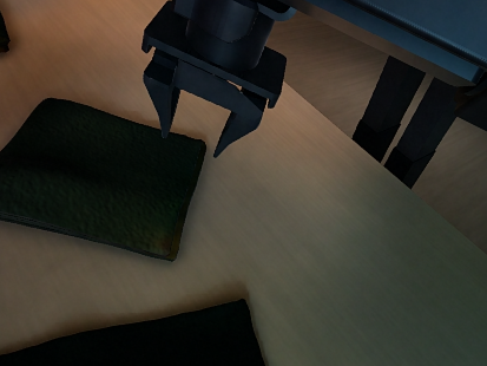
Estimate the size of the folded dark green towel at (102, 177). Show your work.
True span ≈ 16.8 cm
Edges: (0, 152), (190, 200)
Span in the image = √((190 - 0)² + (200 - 152)²) = 196 px
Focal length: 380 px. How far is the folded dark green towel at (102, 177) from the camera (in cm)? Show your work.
Depth = focal length · true span / span in the image = 380 · 16.8 / 196 = 32.6 cm
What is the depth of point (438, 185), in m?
1.67
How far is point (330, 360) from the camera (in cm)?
29.2
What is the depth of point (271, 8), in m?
0.24
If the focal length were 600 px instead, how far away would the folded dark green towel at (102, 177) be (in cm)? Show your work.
Depth = focal length · true span / span in the image = 600 · 16.8 / 196 = 51.4 cm
